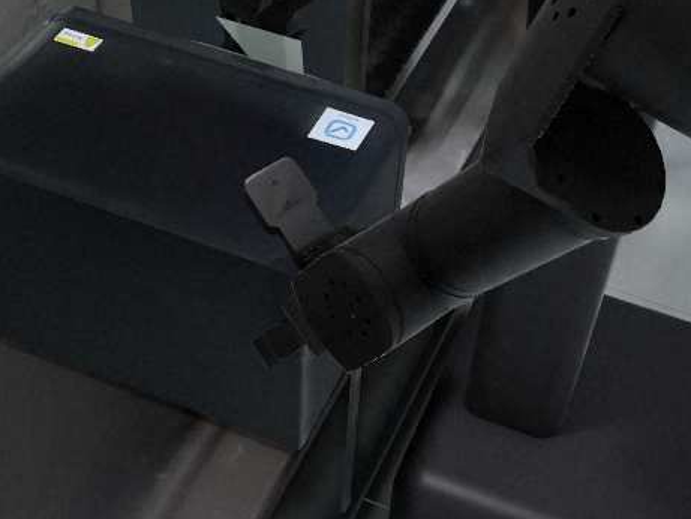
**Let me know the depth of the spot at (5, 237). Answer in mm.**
1122 mm

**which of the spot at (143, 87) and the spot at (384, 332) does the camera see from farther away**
The spot at (143, 87)

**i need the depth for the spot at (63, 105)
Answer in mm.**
1122 mm

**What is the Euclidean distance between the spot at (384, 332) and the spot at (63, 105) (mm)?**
551 mm

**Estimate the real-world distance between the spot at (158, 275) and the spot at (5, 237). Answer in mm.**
176 mm

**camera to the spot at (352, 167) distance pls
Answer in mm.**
1079 mm

